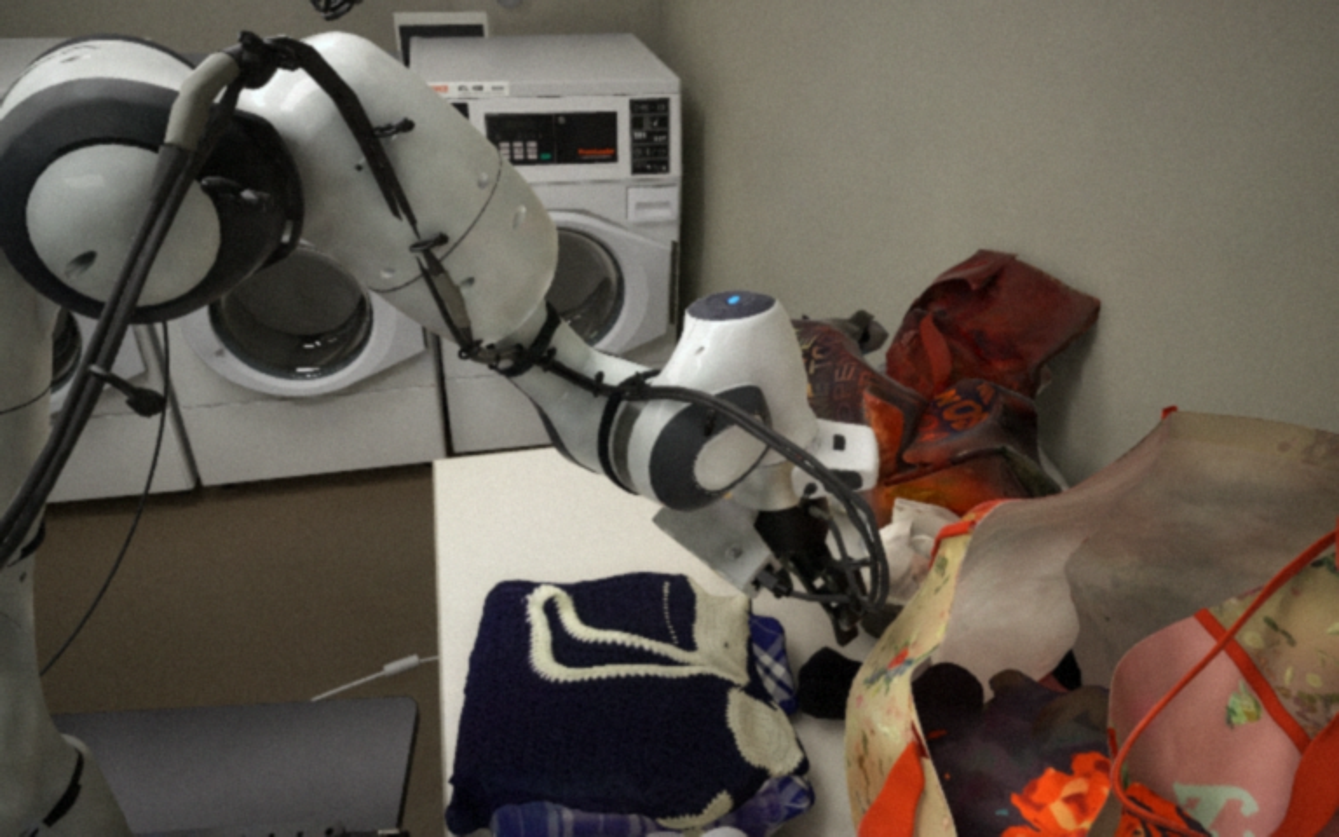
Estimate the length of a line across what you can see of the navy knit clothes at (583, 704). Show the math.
Real size: about 29.4 cm
Edge pixels: (463, 704), (779, 704)
Apparent size = 779 - 463 = 316 px
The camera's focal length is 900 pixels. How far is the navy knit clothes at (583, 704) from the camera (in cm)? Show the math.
Depth = focal length * real size / apparent size = 900 * 29.4 / 316 = 83.7 cm
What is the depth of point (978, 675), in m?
0.886
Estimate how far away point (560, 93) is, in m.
2.303
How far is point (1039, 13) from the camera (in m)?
1.068
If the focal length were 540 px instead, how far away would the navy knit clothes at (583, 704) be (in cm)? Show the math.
Depth = focal length * real size / apparent size = 540 * 29.4 / 316 = 50.2 cm
